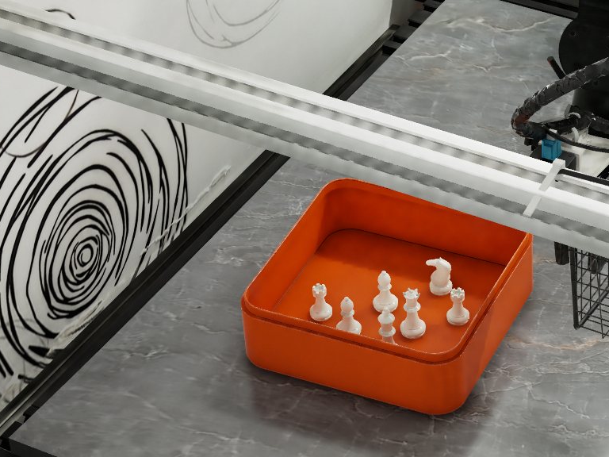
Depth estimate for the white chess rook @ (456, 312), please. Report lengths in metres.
1.80 m
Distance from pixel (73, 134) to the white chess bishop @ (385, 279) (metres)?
0.28 m
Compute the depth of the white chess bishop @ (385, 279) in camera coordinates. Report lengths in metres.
1.81 m
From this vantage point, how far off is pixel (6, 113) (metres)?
1.73 m
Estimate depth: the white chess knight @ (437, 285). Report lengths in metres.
1.83 m
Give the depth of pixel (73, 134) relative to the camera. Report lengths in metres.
1.82 m
